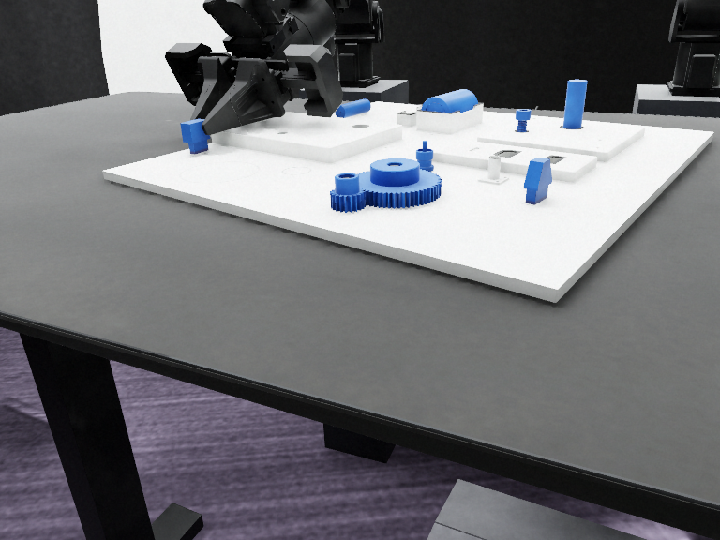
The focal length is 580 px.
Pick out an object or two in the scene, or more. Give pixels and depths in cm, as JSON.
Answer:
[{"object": "small blue block", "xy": [533, 177], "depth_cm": 36.4}, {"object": "large blue toothed wheel", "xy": [379, 192], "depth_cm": 37.0}, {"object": "small blue gear", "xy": [344, 201], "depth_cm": 36.5}, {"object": "large blue cylinder", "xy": [450, 104], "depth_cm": 55.8}, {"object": "blue peg", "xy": [577, 97], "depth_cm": 51.4}]

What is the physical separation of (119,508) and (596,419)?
2.875 feet

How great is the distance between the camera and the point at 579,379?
21.8 cm

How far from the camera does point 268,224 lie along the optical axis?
1.238ft

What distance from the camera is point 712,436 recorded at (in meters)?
0.19

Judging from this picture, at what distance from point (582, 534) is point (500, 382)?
0.91m

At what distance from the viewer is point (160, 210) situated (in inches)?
16.13

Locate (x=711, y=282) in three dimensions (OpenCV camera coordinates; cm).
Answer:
(17.1, 0.6, 28.5)

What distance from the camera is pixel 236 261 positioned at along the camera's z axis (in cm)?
32.6

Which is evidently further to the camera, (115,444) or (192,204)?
(115,444)

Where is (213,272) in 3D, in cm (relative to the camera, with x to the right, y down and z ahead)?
(-7.9, 0.1, 31.4)

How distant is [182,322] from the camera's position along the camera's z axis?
0.27 meters

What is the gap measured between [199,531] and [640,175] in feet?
3.21

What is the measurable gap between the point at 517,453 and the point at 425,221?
18.7cm

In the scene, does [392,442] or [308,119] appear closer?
[392,442]

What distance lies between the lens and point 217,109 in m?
0.52

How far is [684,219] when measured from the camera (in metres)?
0.36

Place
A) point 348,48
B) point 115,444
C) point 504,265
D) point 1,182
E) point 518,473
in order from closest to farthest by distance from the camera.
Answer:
1. point 518,473
2. point 504,265
3. point 1,182
4. point 115,444
5. point 348,48
